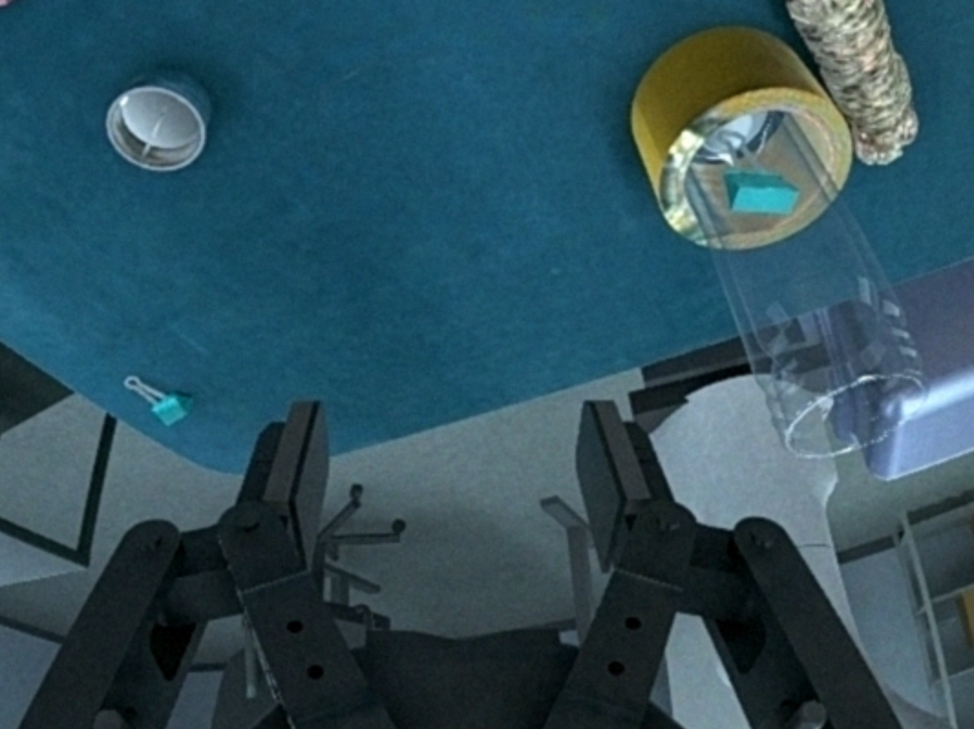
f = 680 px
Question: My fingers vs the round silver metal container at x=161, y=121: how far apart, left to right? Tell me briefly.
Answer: Approximately 14.2 centimetres left.

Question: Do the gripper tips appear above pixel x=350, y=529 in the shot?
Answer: Yes.

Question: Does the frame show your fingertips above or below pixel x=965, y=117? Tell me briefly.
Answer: The fingertips appear below pixel x=965, y=117 in the frame.

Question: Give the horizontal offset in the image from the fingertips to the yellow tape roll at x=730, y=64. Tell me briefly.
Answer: Estimate: 12.5 centimetres right.

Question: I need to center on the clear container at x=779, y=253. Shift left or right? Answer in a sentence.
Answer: That's right.

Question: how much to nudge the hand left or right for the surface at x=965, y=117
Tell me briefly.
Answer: 31.4 centimetres right to line up with the surface at x=965, y=117.

